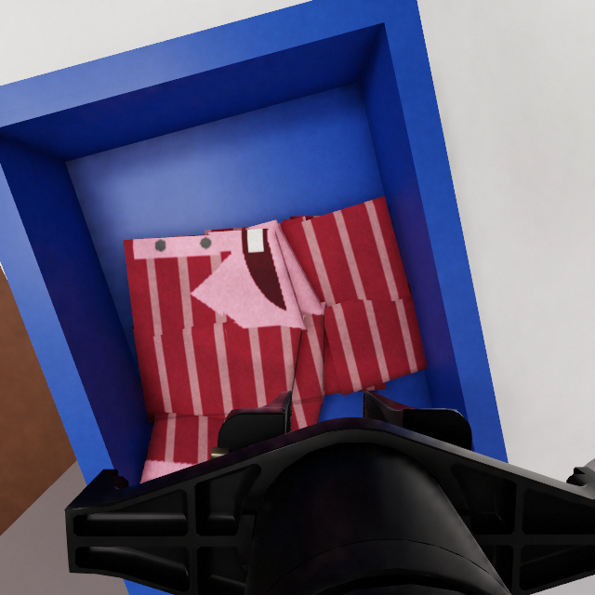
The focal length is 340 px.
How much distance lies between the spot at pixel (x=490, y=433) and the spot at pixel (x=472, y=407), point to point, in metres?

0.024 m

Quick one: how much further out is the spot at pixel (x=472, y=407) than the spot at pixel (x=101, y=99), in metres?

0.033 m

Measure how far the spot at pixel (x=446, y=369) and the spot at pixel (x=101, y=99) are from each other. Give it in metres.

0.290 m

